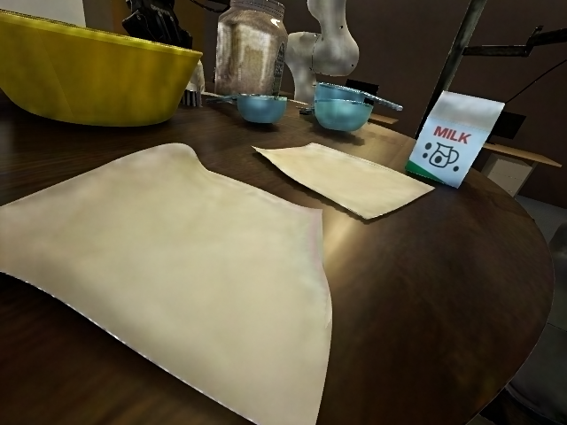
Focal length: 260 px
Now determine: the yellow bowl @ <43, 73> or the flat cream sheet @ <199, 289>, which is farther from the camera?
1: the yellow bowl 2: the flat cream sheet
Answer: 1
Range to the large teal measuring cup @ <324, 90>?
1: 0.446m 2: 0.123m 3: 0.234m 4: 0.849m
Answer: 1
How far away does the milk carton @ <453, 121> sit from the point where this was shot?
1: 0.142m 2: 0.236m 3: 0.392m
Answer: 2
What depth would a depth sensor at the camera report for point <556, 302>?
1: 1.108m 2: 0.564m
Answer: 1
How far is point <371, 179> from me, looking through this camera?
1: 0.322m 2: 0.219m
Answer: 2
